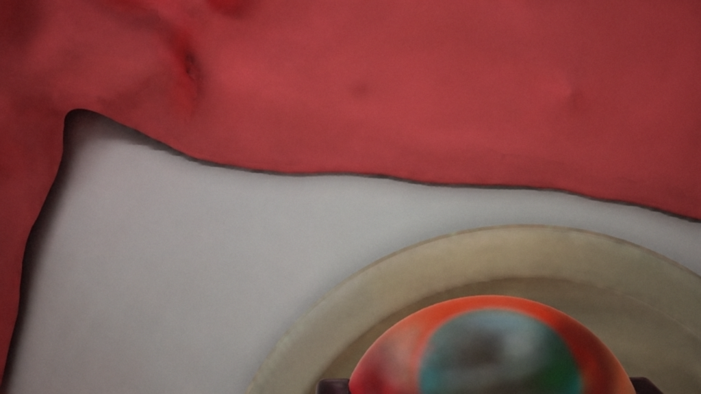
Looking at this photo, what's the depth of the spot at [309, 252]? 23 centimeters.
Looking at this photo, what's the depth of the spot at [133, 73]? 20 centimeters.
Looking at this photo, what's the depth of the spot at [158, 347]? 22 centimeters.
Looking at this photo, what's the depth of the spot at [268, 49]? 22 centimeters.
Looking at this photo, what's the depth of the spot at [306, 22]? 22 centimeters.
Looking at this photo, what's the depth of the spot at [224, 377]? 22 centimeters.
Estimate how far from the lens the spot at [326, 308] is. 19 centimeters.
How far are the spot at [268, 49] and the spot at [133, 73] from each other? 4 centimeters.
